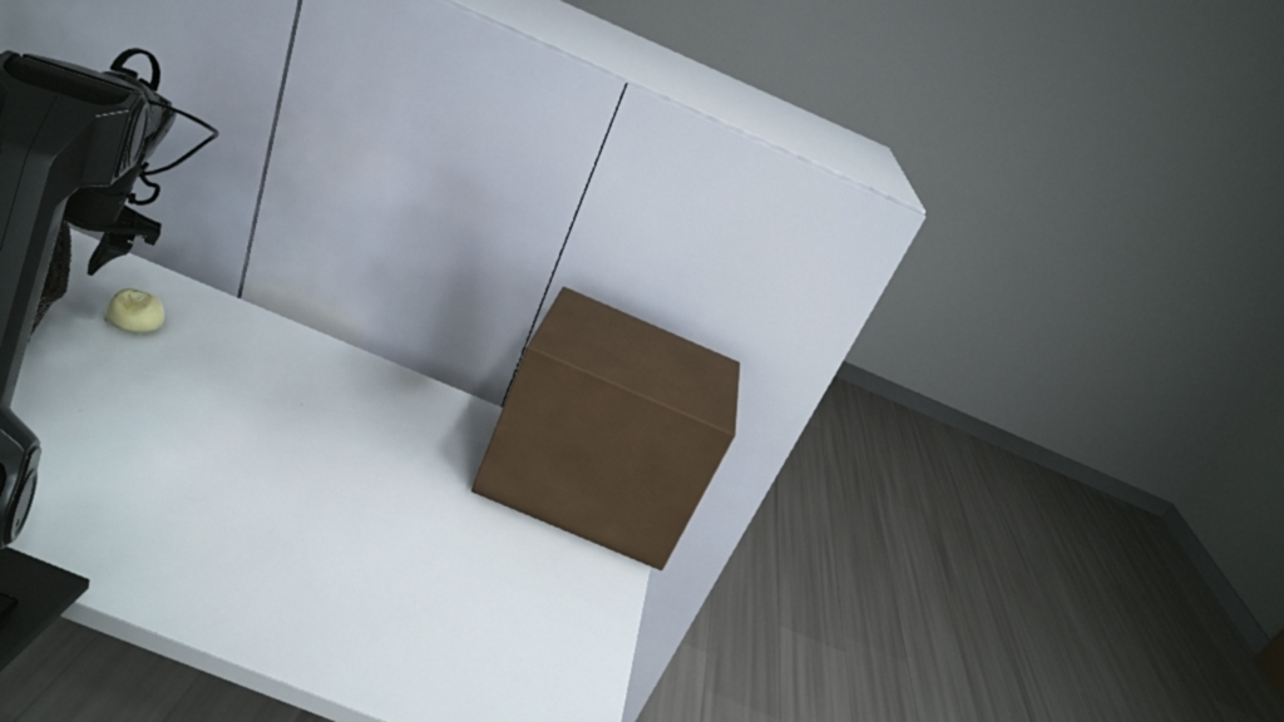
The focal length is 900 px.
Query: The cardboard carton: how wide?
Result: 25.8cm.
Query: What is the depth value of the pale yellow dome?
Result: 112.1cm.
